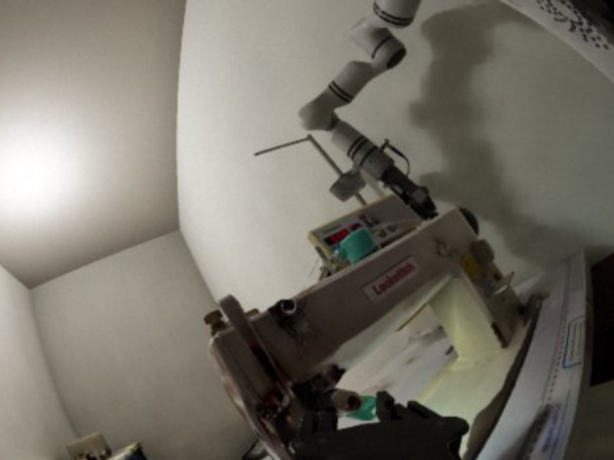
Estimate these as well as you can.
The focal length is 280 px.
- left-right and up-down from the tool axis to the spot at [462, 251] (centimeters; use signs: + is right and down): 21.0, -12.9
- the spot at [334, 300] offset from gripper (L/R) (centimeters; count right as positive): -0.3
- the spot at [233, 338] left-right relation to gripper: left
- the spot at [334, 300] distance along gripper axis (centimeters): 7.1
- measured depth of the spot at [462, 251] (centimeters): 35.4
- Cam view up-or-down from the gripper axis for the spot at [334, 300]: up
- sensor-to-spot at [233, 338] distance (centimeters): 20.9
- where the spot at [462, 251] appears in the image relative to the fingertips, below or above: above
